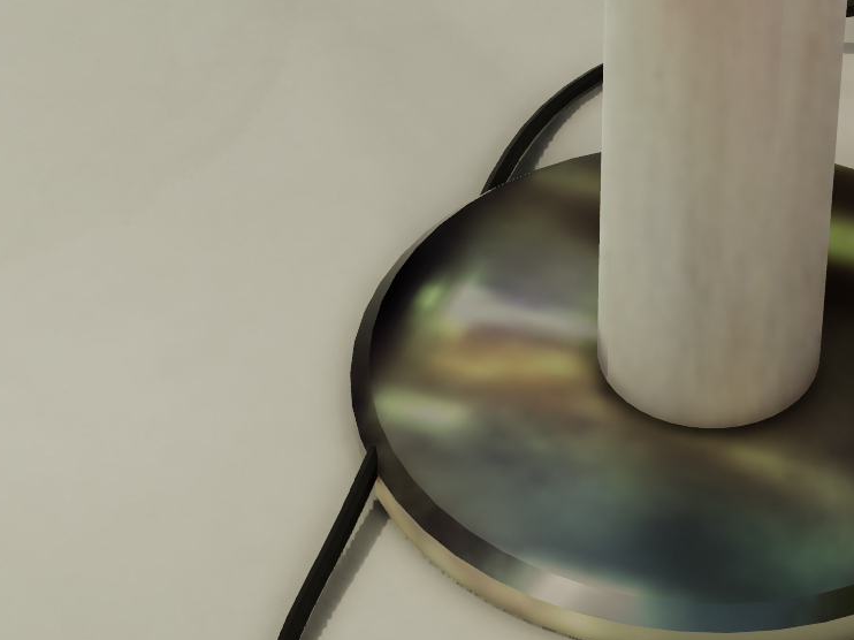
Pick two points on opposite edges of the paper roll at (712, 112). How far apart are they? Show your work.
Actual size ≈ 5.7 cm
Opposite edges: (601, 109), (837, 116)
Size in the image = √((837 - 601)² + (116 - 109)²) = 236 px
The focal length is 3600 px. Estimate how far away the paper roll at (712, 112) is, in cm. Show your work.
Depth = focal length × actual size / size in the image = 3600 × 5.7 / 236 = 86.9 cm
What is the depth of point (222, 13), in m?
1.070
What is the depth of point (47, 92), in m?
1.039
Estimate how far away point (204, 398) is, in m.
0.945
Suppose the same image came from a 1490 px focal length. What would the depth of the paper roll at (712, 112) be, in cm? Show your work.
Depth = focal length × actual size / size in the image = 1490 × 5.7 / 236 = 36.0 cm
